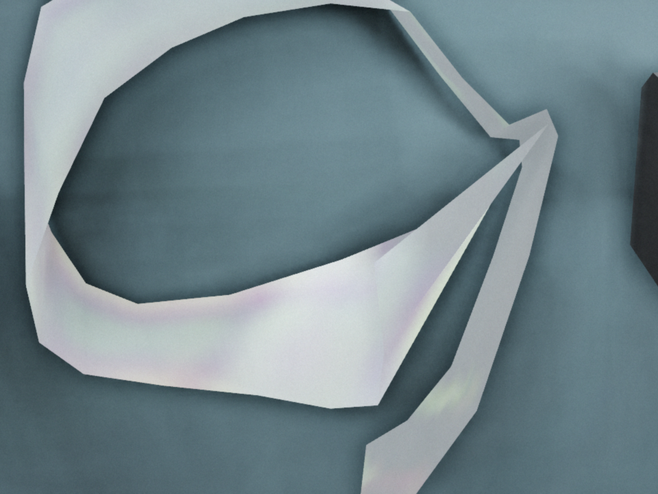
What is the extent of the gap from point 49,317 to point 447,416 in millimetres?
36

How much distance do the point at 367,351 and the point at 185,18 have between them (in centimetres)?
3.3

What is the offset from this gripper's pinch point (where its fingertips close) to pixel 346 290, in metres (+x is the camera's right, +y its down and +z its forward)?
(0.006, 0.010, 0.007)

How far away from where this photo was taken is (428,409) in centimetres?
8.1

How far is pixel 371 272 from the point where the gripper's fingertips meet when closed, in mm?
13

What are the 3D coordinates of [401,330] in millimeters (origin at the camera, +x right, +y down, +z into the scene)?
(6, 7, 76)

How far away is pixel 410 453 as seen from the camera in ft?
0.26

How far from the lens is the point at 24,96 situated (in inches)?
3.22

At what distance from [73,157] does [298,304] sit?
2.6cm

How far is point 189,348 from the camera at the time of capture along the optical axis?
0.09 m

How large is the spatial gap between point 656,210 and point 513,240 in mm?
12

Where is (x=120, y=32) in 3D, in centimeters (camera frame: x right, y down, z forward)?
(-1.7, -1.7, 7.2)

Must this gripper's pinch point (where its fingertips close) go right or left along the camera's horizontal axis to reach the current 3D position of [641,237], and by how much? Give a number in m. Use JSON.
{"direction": "right", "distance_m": 0.031}

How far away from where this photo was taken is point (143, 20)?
2.84 inches

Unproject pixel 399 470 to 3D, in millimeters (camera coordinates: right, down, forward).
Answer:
(6, 19, 77)

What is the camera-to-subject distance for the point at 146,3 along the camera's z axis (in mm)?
73

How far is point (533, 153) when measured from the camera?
8.1cm

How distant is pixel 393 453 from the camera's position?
3.17 inches

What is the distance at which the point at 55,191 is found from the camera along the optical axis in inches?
2.86
